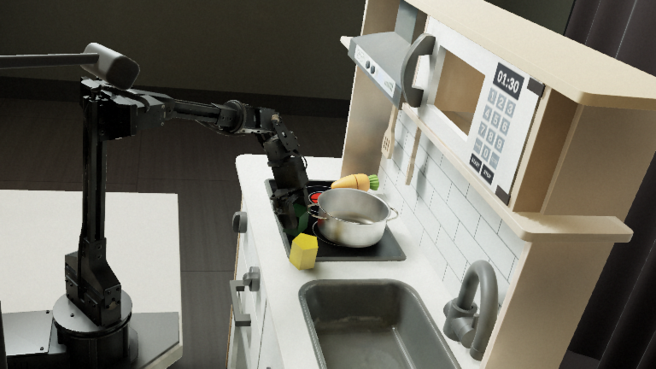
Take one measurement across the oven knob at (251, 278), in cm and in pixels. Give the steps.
Real size ≈ 4.0 cm
Opposite edges: (251, 266), (251, 291)
Apparent size = 291 − 266 = 25 px
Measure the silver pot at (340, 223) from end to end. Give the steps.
Real size ≈ 12.4 cm
Opposite edges: (322, 193), (379, 239)
Apparent size = √((379 − 322)² + (239 − 193)²) = 73 px
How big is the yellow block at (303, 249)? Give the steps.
Real size ≈ 5.2 cm
Opposite edges: (300, 269), (307, 235)
Apparent size = √((307 − 300)² + (269 − 235)²) = 35 px
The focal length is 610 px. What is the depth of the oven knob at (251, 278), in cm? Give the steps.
Distance from the camera = focal length × real size / apparent size = 610 × 4.0 / 25 = 97.6 cm
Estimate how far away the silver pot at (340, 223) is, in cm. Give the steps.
Distance from the camera = focal length × real size / apparent size = 610 × 12.4 / 73 = 103.6 cm
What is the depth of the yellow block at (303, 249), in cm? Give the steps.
Distance from the camera = focal length × real size / apparent size = 610 × 5.2 / 35 = 90.6 cm
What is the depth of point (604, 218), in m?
0.596
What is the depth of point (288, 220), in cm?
97.1
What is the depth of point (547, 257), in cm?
61.1
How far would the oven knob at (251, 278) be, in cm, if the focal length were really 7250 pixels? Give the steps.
Distance from the camera = focal length × real size / apparent size = 7250 × 4.0 / 25 = 1160.0 cm
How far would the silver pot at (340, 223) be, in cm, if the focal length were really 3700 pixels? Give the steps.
Distance from the camera = focal length × real size / apparent size = 3700 × 12.4 / 73 = 628.5 cm
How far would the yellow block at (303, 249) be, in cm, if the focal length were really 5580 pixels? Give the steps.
Distance from the camera = focal length × real size / apparent size = 5580 × 5.2 / 35 = 829.0 cm
